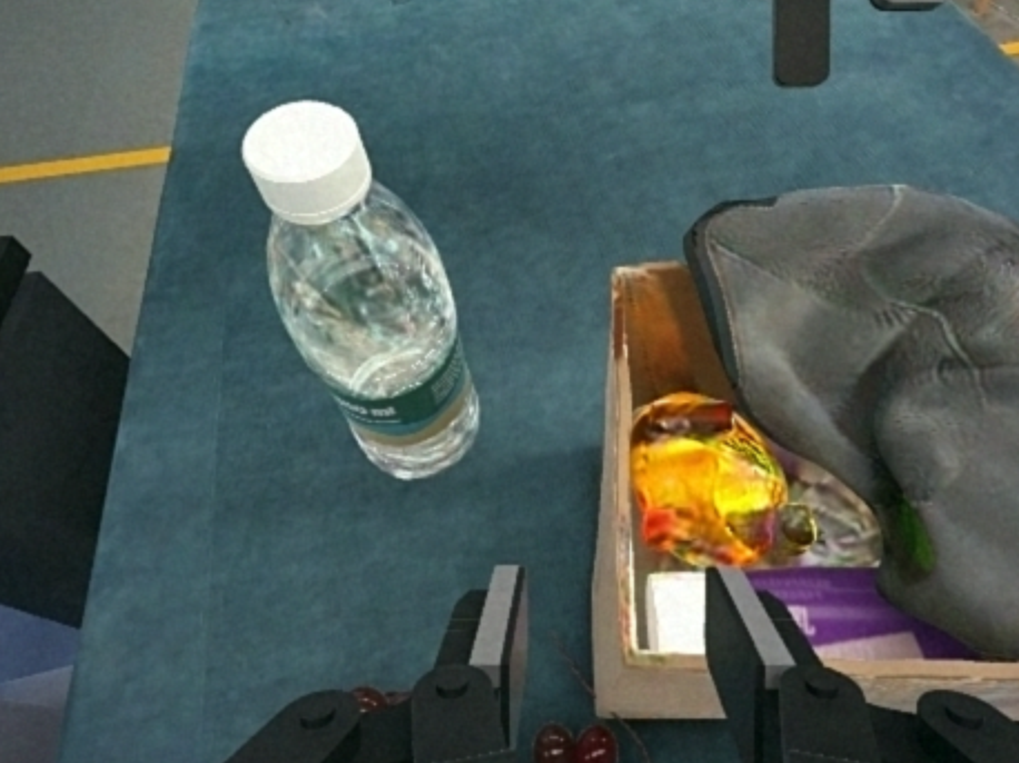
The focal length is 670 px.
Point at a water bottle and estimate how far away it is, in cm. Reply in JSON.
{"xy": [354, 314], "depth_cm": 22.4}
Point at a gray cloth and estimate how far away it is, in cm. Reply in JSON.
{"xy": [893, 377], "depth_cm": 24.8}
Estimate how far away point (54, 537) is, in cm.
46.1
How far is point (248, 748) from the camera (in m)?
0.089
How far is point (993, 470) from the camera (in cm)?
20.7
